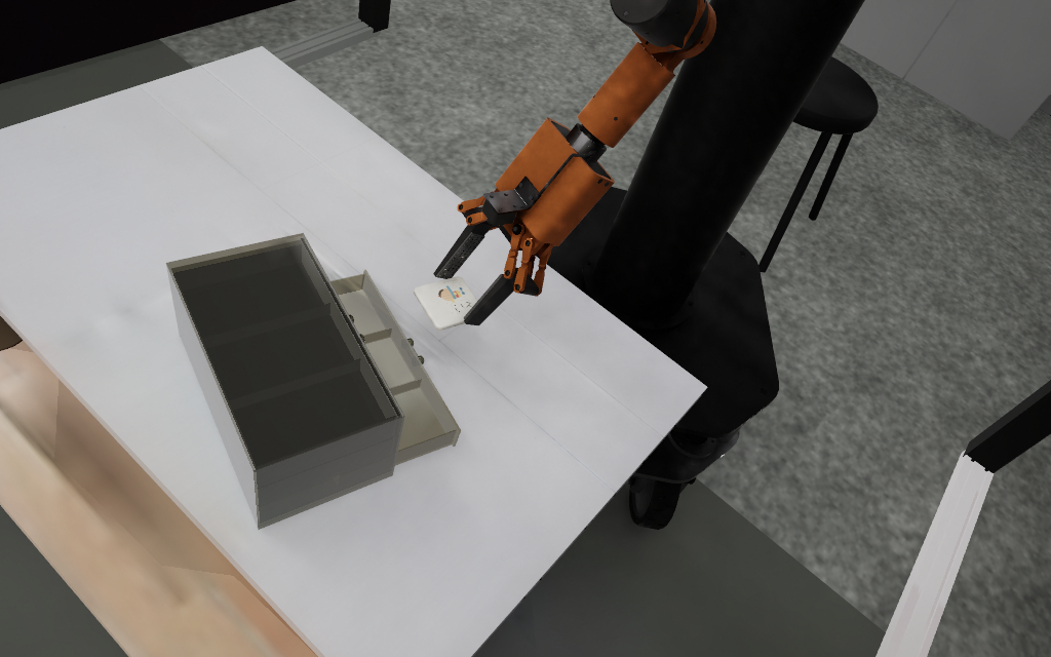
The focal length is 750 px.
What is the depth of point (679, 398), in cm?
85.0
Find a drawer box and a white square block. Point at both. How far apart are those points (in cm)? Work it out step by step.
Drawer box: pixel (289, 380), depth ≈ 62.9 cm
White square block: pixel (436, 304), depth ≈ 75.4 cm
Difference in the image plane ≈ 12.8 cm
Depth difference = 75.4 - 62.9 = 12.5 cm
Distance = √(difference in the image plane² + depth difference²) = √(12.8² + 12.5²) = 17.9 cm
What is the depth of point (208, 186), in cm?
88.7
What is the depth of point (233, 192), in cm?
89.0
